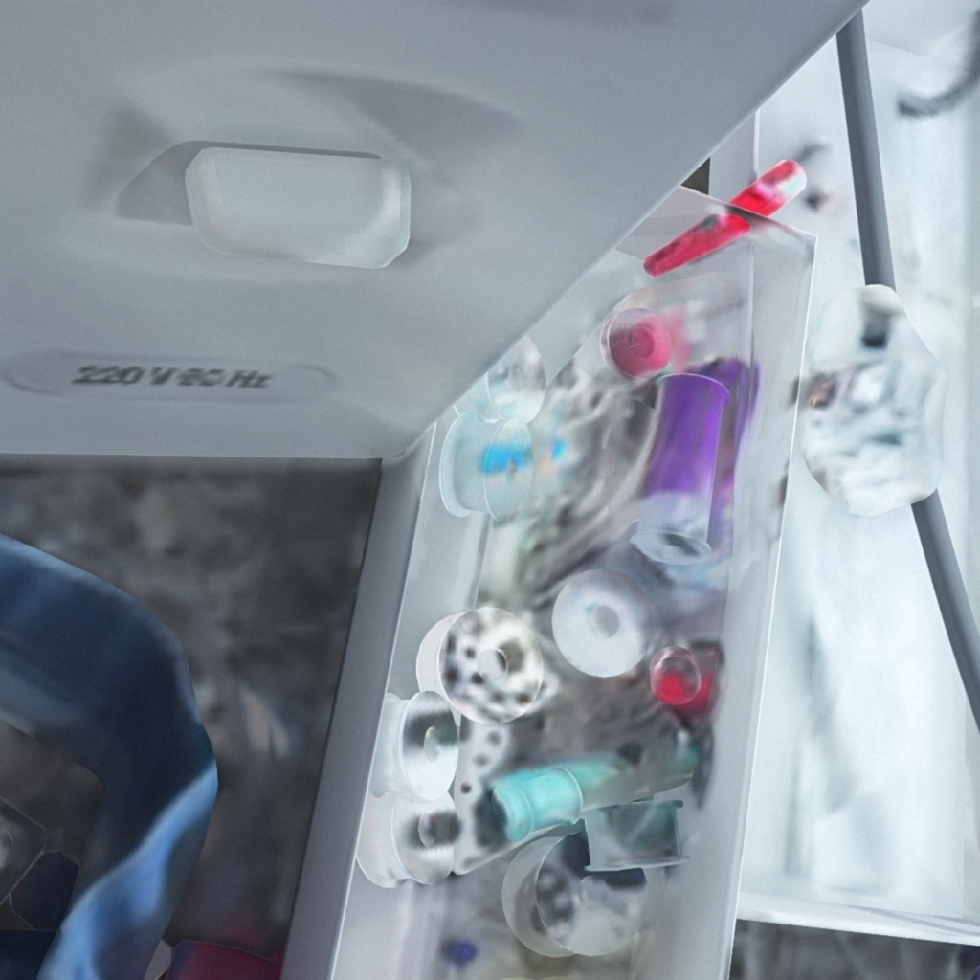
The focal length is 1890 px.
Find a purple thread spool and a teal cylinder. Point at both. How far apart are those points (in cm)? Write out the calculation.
Purple thread spool: pixel (675, 524), depth ≈ 35.6 cm
Teal cylinder: pixel (545, 800), depth ≈ 34.2 cm
Gap in the image plane ≈ 5.5 cm
Depth gap = 35.6 − 34.2 = 1.4 cm
Distance = √(gap in the image plane² + depth gap²) = √(5.5² + 1.4²) = 5.7 cm
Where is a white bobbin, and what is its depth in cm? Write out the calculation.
Position in the image: (603, 608)
Edge pixels: (602, 568), (602, 676)
Apparent size = 676 − 568 = 108 px
Physical size ≈ 2.0 cm
Distance = focal length × physical size / apparent size = 1890 × 2.0 / 108 = 35.0 cm
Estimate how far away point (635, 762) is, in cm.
35.9
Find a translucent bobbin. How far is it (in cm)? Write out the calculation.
Position in the image: (581, 923)
Edge pixels: (501, 896), (647, 891)
Apparent size = √((647 − 501)² + (896 − 891)²) = 146 px
Physical size ≈ 2.8 cm
Distance = focal length × physical size / apparent size = 1890 × 2.8 / 146 = 36.2 cm
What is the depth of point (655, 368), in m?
0.38
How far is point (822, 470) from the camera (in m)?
0.37
